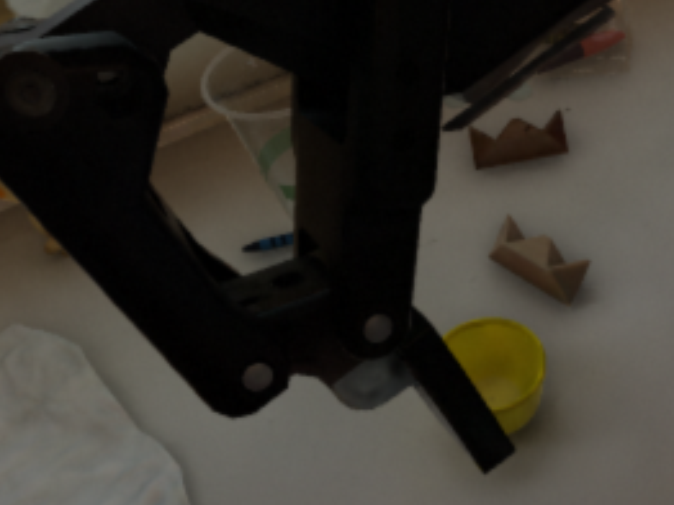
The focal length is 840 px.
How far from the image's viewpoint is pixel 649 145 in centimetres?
54.5

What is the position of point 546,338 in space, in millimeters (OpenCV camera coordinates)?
(118, 48, 457)

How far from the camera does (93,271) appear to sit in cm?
11.0

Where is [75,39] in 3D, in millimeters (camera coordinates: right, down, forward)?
(-30, -25, 104)

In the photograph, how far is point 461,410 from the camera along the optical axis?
14.2 centimetres

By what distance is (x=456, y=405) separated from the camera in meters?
0.141

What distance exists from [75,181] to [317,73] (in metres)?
0.035

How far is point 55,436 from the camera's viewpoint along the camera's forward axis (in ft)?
1.615

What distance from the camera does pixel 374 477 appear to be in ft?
1.389

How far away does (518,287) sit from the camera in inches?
19.20

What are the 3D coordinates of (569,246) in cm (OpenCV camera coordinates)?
(14.3, -0.3, 50.0)

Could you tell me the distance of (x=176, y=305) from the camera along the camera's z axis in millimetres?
115

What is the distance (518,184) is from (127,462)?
0.295 meters

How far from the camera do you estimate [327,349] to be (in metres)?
0.132
